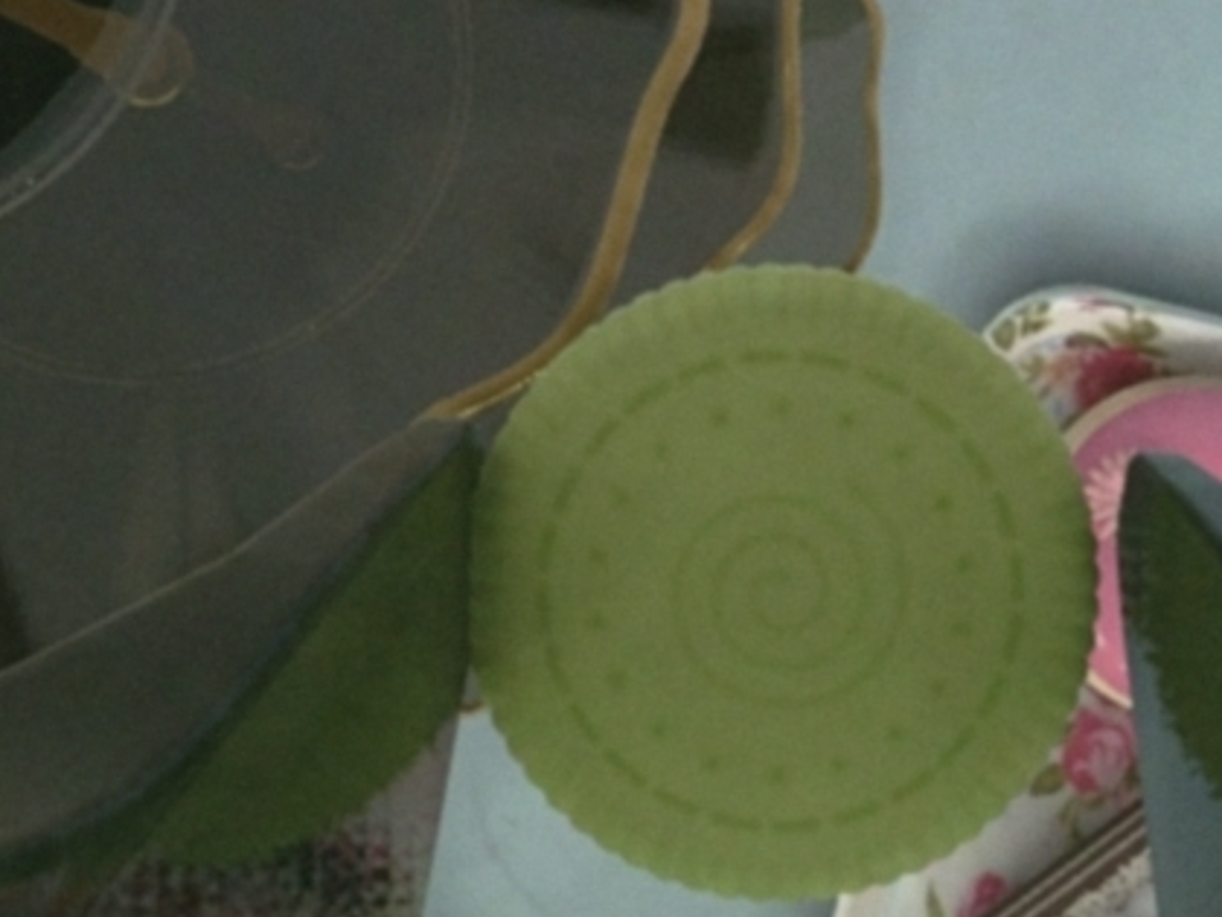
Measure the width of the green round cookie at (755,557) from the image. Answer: roughly 4.6 centimetres
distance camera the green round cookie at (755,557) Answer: Approximately 14.4 centimetres.
